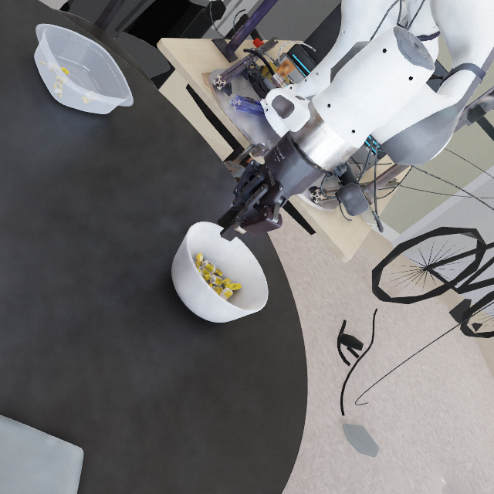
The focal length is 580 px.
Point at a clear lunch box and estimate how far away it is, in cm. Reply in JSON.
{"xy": [88, 71], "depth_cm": 108.8}
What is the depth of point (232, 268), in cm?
94.7
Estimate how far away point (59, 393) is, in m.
0.638
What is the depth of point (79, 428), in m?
0.628
